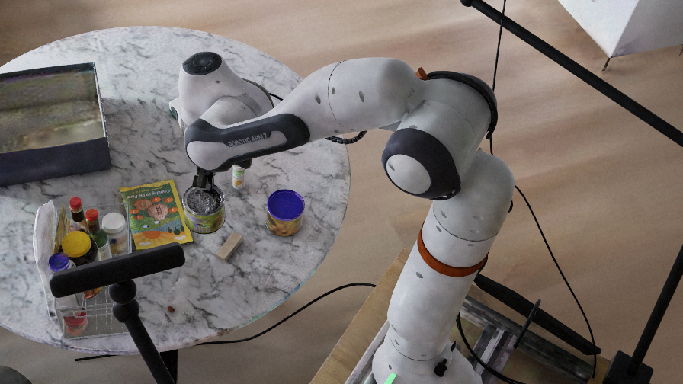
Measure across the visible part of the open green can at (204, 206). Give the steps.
True size ≈ 8.7 cm
Endpoints: (203, 191), (206, 233)
Size in the image = √((206 - 203)² + (233 - 191)²) = 42 px
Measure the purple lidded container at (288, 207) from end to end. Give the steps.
True size ≈ 8.7 cm
Endpoints: (266, 204), (304, 204)
Size in the image = 304 - 266 = 38 px
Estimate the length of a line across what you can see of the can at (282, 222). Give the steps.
True size ≈ 8.5 cm
Endpoints: (266, 220), (301, 226)
Size in the image = √((301 - 266)² + (226 - 220)²) = 36 px
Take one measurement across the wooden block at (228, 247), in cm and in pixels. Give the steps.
True size ≈ 7.6 cm
Endpoints: (219, 259), (239, 234)
Size in the image = √((239 - 219)² + (259 - 234)²) = 32 px
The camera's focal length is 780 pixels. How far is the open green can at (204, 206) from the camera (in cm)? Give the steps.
Distance from the camera = focal length · true size / size in the image = 780 · 8.7 / 42 = 161.6 cm
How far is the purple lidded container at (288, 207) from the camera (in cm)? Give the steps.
Distance from the camera = focal length · true size / size in the image = 780 · 8.7 / 38 = 178.6 cm
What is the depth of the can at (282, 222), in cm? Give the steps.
Distance from the camera = focal length · true size / size in the image = 780 · 8.5 / 36 = 184.2 cm
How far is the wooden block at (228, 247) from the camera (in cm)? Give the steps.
Distance from the camera = focal length · true size / size in the image = 780 · 7.6 / 32 = 185.2 cm
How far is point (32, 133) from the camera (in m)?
1.965
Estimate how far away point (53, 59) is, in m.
2.155
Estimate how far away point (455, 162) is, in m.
1.072
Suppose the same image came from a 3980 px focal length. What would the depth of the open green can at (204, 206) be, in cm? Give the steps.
Distance from the camera = focal length · true size / size in the image = 3980 · 8.7 / 42 = 824.4 cm
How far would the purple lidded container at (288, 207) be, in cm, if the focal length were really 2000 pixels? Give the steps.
Distance from the camera = focal length · true size / size in the image = 2000 · 8.7 / 38 = 457.9 cm
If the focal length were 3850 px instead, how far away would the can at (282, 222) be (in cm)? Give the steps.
Distance from the camera = focal length · true size / size in the image = 3850 · 8.5 / 36 = 909.0 cm
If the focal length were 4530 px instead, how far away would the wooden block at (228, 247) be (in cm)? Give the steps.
Distance from the camera = focal length · true size / size in the image = 4530 · 7.6 / 32 = 1075.9 cm
